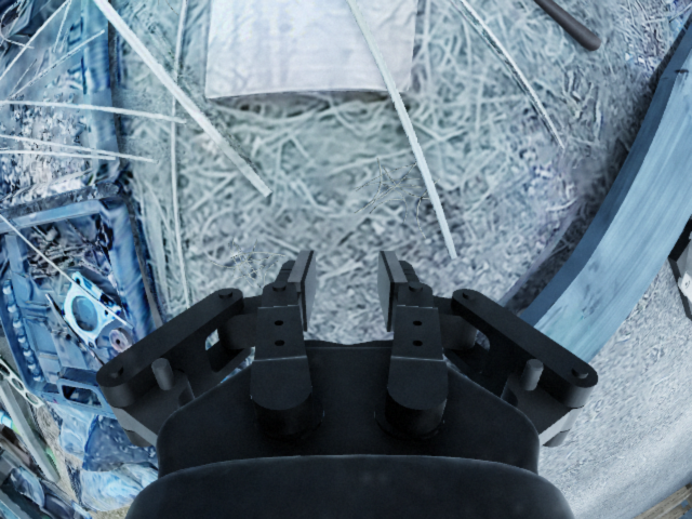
Tell me the distance from the viewpoint to the dark grey rod at 553,9. (Unit: cm) No need to be exact.
Answer:
The dark grey rod at 553,9 sits about 23 cm away.
How far away does the long pale strip at 193,111 sit from the point where this was shot? (Unit: cm) No need to be exact.
Answer:
Close to 26 cm.
What's the straight distance from the long pale strip at 193,111 over to the metal gasket at 87,335? (Unit: cm) No need to be exact.
Answer:
Straight line: 31 cm.
The dark grey rod at 553,9 from the pale thin stick at 429,182, distance? (Unit: cm) No need to be exact.
Answer:
Looks like 25 cm.
Which has the larger depth value, the spot at pixel 454,316 or the pale thin stick at 429,182?
Answer:
It would be the pale thin stick at 429,182.
Tell me the distance between the spot at pixel 251,220 and the spot at pixel 218,116. (Unit: cm) No need to be exact.
Answer:
roughly 11 cm
